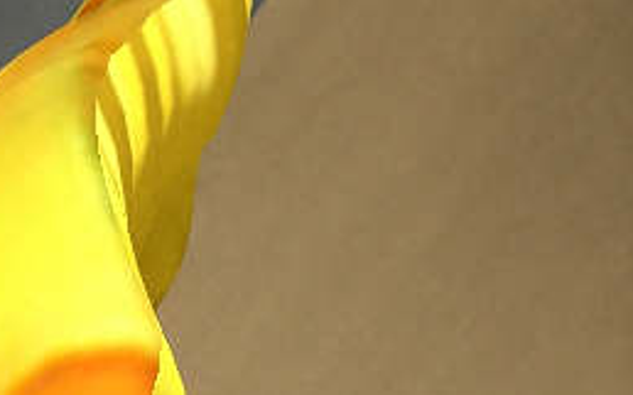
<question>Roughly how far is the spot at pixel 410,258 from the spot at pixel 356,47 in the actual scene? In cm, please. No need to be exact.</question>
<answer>7 centimeters</answer>
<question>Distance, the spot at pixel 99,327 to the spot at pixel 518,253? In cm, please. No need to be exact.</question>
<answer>43 centimeters</answer>
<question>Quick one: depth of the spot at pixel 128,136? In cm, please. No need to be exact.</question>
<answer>19 centimeters</answer>
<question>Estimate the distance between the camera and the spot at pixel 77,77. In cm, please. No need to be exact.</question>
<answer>18 centimeters</answer>
